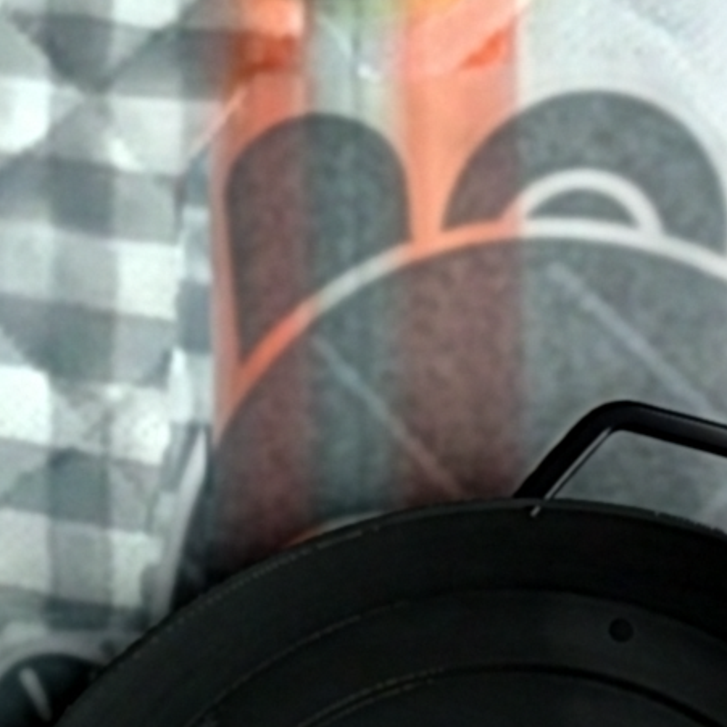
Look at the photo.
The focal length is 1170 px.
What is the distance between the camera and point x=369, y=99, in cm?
17.2

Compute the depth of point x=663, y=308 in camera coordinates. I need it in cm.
17.0

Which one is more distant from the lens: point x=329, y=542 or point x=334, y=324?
point x=334, y=324

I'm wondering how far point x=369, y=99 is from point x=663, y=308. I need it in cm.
5.2

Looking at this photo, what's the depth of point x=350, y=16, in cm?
17.4

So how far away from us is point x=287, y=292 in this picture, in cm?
17.0

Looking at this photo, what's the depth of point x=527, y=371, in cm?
16.9

